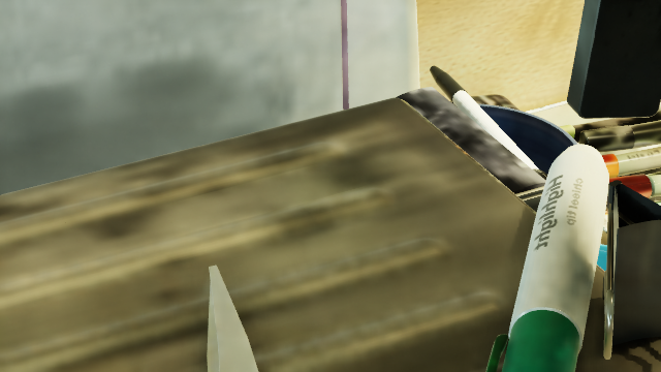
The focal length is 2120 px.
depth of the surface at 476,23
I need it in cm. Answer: 143.6 centimeters
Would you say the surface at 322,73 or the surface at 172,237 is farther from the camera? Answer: the surface at 322,73
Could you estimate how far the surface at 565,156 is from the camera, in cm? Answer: 53.8 centimeters
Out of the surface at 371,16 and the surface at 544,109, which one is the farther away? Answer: the surface at 544,109
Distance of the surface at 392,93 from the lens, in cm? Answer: 69.7 centimeters
